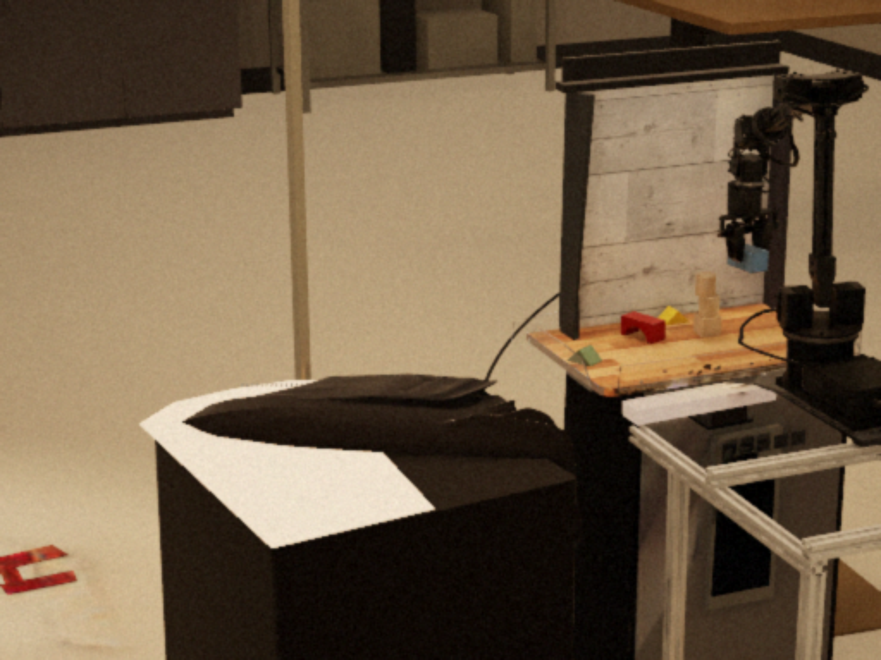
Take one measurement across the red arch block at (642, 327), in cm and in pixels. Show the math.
Physical span ≈ 6.6 cm
Endpoints: (621, 321), (665, 334)
Apparent span = √((665 - 621)² + (334 - 321)²) = 46 px
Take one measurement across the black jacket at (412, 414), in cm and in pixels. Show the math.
Physical span ≈ 45.0 cm
Endpoints: (241, 397), (564, 430)
Apparent span = √((564 - 241)² + (430 - 397)²) = 325 px
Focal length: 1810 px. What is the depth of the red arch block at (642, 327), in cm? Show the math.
Distance from the camera = focal length × physical span / apparent span = 1810 × 6.6 / 46 = 259.7 cm
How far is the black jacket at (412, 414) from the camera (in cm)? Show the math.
Distance from the camera = focal length × physical span / apparent span = 1810 × 45.0 / 325 = 250.6 cm
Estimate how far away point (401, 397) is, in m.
2.40
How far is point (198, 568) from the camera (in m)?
2.33
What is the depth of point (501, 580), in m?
2.23
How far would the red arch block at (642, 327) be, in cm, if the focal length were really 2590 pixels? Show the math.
Distance from the camera = focal length × physical span / apparent span = 2590 × 6.6 / 46 = 371.6 cm
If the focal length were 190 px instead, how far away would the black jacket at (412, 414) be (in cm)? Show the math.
Distance from the camera = focal length × physical span / apparent span = 190 × 45.0 / 325 = 26.3 cm
